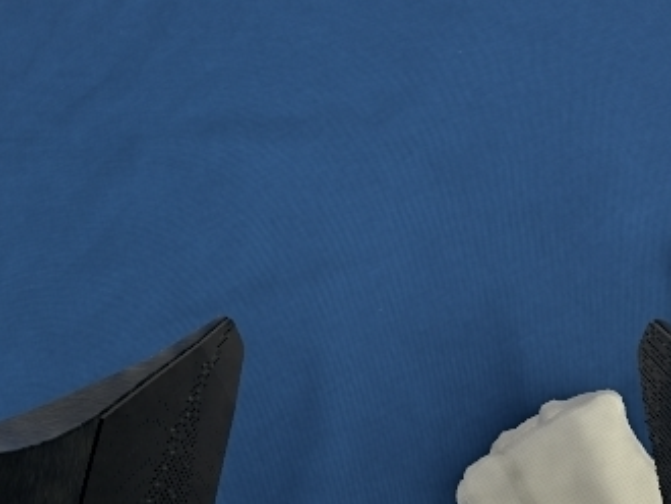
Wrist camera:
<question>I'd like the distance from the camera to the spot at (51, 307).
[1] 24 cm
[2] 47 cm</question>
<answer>[1] 24 cm</answer>
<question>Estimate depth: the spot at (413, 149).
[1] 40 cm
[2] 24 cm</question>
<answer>[2] 24 cm</answer>
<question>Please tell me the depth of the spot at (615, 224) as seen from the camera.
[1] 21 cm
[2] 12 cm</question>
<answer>[1] 21 cm</answer>
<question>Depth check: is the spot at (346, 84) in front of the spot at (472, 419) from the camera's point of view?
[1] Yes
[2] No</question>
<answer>[2] No</answer>
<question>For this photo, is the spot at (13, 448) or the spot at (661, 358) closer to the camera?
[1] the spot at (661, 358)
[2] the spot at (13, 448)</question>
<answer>[2] the spot at (13, 448)</answer>
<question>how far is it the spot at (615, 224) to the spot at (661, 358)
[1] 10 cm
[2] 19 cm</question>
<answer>[1] 10 cm</answer>
